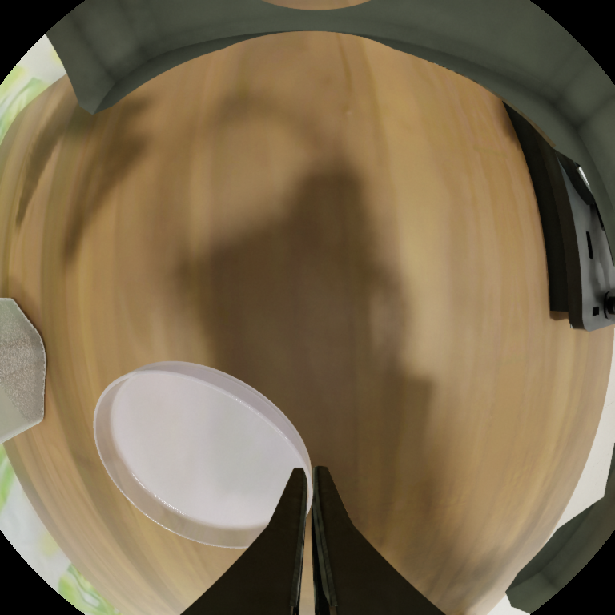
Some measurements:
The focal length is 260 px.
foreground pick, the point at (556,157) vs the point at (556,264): the point at (556,157)
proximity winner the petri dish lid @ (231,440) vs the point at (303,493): the point at (303,493)
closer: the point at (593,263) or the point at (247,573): the point at (247,573)
